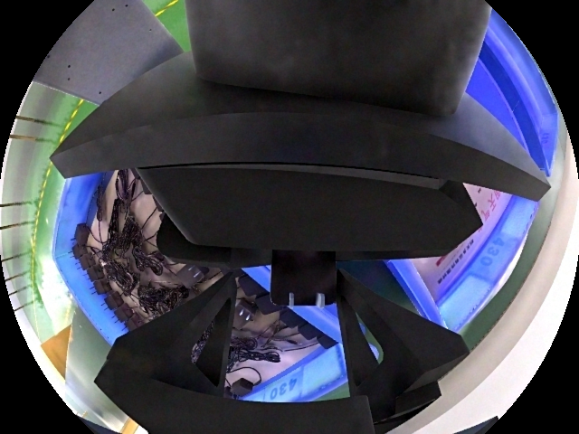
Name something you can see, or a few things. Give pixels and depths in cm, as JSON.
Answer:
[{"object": "black adapter", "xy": [241, 387], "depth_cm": 31.7}]

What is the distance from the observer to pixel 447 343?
3.4 cm

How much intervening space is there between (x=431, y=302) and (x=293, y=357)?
27.3cm

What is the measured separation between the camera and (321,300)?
3.00 inches

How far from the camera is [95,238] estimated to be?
0.312 metres

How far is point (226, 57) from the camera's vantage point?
0.017 m

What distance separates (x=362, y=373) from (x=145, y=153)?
0.352 ft

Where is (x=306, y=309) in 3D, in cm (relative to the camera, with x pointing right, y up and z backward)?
(2.0, -11.3, -22.8)

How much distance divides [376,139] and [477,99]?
515mm

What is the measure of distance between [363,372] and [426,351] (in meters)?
0.052

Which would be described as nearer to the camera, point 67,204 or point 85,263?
point 67,204

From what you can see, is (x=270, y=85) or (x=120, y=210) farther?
(x=120, y=210)

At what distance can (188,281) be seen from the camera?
0.285 metres

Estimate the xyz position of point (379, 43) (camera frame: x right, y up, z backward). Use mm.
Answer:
(8, 16, -12)

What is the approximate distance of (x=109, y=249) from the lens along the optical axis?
0.304m

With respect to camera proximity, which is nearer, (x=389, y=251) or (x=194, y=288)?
(x=389, y=251)

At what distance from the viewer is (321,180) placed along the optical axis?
0.086ft

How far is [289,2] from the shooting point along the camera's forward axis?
0.034 feet
